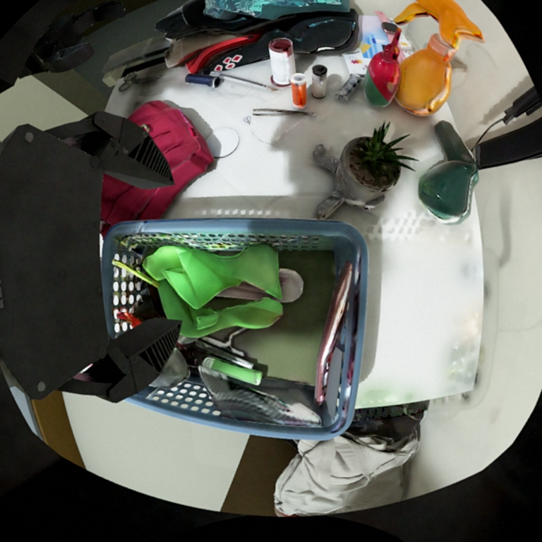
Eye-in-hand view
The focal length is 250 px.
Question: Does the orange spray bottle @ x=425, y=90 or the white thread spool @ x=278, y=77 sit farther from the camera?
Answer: the white thread spool

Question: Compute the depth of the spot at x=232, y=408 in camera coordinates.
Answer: approximately 241mm

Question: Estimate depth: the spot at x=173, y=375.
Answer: approximately 258mm

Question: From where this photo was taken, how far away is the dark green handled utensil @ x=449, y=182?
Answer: approximately 207mm

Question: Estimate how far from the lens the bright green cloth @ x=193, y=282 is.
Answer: approximately 224mm

